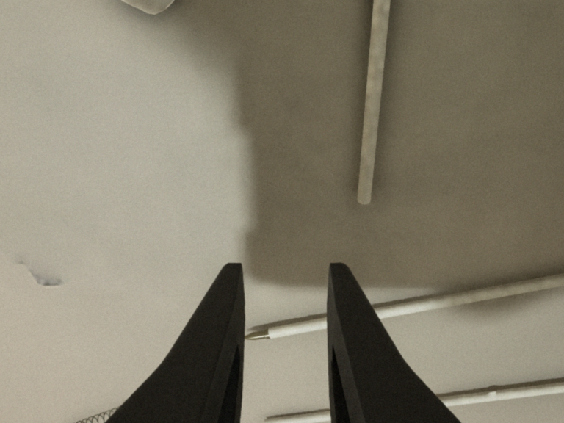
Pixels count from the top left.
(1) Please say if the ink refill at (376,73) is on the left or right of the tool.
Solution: right
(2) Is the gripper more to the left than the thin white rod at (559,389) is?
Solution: yes
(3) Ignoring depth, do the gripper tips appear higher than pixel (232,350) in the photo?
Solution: yes
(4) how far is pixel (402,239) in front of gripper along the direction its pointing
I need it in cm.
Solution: 3 cm
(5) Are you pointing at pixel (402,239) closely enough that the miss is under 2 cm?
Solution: no
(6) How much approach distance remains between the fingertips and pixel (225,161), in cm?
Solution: 3 cm
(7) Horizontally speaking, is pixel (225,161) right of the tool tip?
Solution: no
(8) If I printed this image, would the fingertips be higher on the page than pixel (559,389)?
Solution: yes
